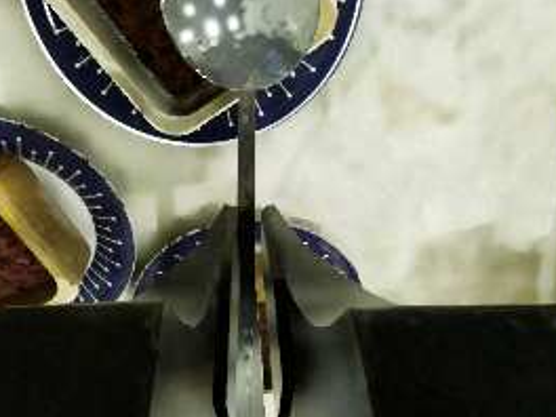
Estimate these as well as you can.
Tell me the distance between the steel spoon at pixel x=230, y=1 and the small square container at pixel x=1, y=205. I need it in centimetres.

15.1

Tell me the distance between point x=266, y=114 and point x=239, y=207. I need it in centimetres.

9.9

Tell me the distance between point x=321, y=213 and point x=140, y=228. I need it in centimetres.

11.2

